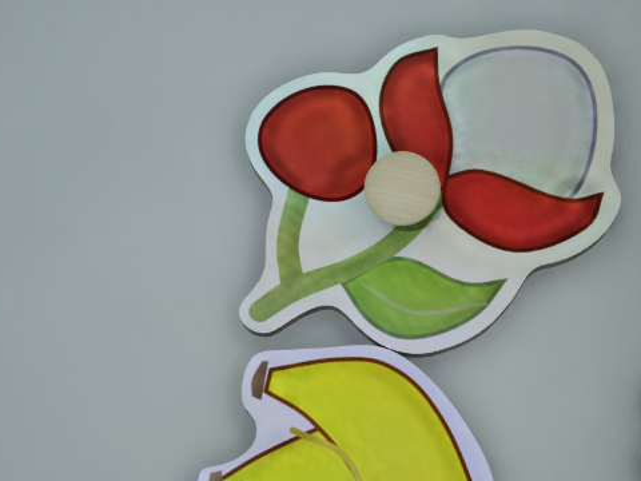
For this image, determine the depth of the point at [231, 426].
I'd estimate 0.385 m.

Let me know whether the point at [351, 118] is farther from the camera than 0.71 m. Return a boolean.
false

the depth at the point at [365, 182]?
Looks like 0.382 m.

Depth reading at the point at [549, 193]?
Around 0.389 m.

